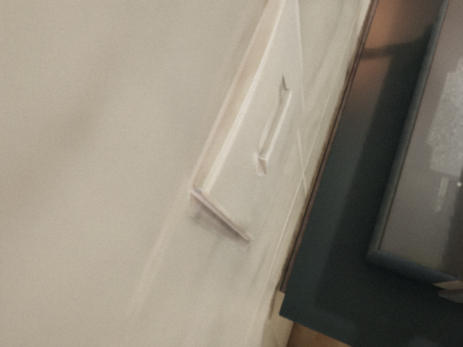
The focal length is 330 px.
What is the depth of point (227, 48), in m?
0.126
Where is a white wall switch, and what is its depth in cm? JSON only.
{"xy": [273, 64], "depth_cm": 15.3}
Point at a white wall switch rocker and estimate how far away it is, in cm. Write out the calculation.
Pixel: (266, 160)
Edge pixels: (261, 166), (290, 89)
Span in pixels = √((290 - 261)² + (166 - 89)²) = 82 px
Actual span ≈ 4.6 cm
Depth = focal length × actual span / span in pixels = 330 × 4.6 / 82 = 18.5 cm
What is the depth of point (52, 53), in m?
0.062
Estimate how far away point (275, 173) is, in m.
0.217
